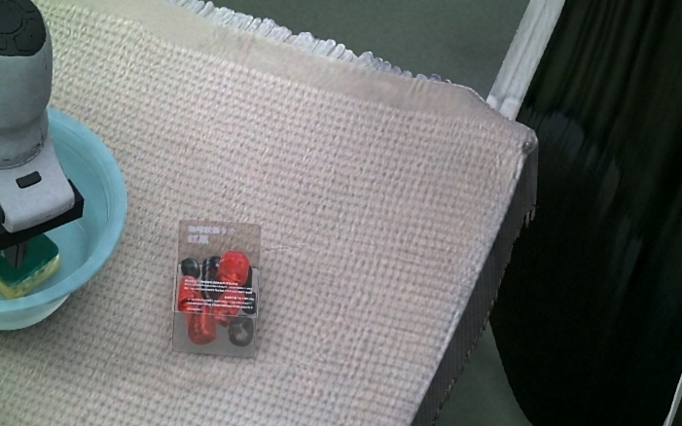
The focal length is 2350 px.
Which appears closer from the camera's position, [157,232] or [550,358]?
[157,232]

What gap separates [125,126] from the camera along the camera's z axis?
8.127 feet

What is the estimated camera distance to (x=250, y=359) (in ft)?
7.62

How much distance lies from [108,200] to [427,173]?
1.159ft

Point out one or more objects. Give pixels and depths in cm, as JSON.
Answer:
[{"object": "clear plastic box", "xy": [229, 308], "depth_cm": 226.0}]

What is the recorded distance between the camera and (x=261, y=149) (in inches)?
97.34

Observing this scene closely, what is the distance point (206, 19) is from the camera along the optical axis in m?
2.57

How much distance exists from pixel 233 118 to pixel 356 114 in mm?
132

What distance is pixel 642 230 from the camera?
2615 mm

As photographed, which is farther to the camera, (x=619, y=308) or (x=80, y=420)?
(x=619, y=308)

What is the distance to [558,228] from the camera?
9.094 feet

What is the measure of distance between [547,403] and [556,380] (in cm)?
6.0

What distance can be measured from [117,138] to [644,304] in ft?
2.15

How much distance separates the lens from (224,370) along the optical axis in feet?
7.59

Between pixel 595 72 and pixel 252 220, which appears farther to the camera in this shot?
pixel 595 72

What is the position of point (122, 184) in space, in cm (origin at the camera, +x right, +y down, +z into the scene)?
(-21.6, -2.8, 232.0)

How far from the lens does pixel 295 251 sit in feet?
7.88

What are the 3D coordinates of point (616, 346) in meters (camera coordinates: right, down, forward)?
(0.327, 0.159, 2.788)
